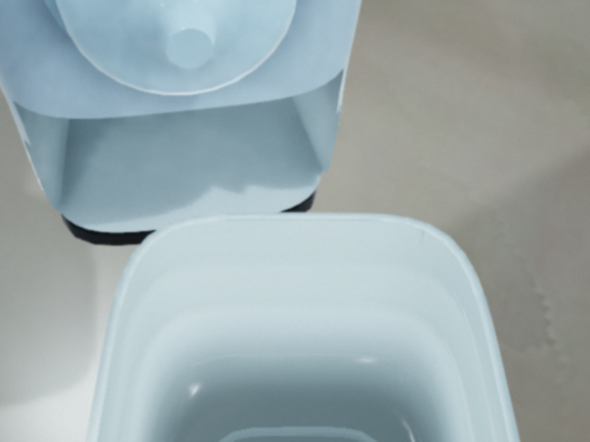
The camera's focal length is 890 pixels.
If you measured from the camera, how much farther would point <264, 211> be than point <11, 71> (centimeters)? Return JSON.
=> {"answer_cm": 3.3}
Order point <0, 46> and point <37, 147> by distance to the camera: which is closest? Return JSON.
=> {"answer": "point <0, 46>"}
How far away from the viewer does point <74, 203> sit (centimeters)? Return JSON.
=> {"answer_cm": 14.8}
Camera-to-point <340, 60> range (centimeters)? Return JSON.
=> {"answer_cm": 12.3}
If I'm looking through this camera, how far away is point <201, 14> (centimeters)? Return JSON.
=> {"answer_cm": 8.3}
